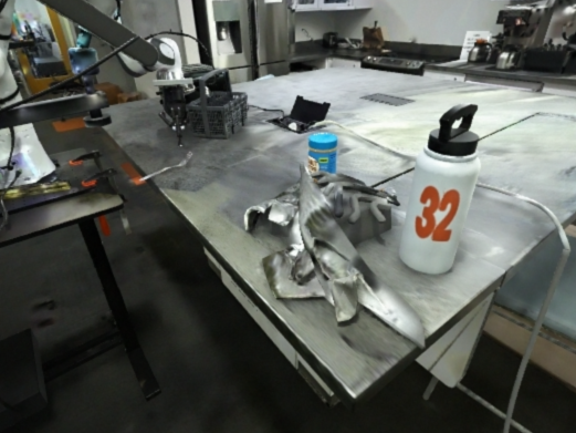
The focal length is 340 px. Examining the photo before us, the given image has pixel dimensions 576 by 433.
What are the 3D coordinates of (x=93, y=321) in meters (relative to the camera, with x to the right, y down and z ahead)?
(-1.011, 0.542, 1.734)

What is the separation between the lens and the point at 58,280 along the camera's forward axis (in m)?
1.994

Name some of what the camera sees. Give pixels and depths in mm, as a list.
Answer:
- robot desk (40, 206): 950 mm
- white cable (525, 357): 826 mm
- white water bottle (436, 173): 506 mm
- grey cutlery basket (217, 121): 1179 mm

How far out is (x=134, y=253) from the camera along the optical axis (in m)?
2.208

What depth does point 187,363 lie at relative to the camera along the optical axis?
1.532 metres

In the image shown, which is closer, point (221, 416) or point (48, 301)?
point (221, 416)

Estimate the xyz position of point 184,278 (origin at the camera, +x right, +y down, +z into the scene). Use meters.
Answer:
(-0.620, 0.365, 1.998)

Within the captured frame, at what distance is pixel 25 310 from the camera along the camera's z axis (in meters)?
1.800

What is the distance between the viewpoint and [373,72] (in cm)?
225.4

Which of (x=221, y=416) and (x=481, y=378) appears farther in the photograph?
(x=481, y=378)

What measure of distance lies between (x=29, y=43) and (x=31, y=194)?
0.735 metres

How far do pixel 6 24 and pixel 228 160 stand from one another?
67.7 cm

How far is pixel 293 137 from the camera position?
1.211 meters

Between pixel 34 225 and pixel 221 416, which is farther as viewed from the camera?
pixel 221 416

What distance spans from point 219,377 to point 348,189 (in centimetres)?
116.1

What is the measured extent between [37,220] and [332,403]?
121.1cm

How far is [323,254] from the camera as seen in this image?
1.944ft

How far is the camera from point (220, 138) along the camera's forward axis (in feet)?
3.984
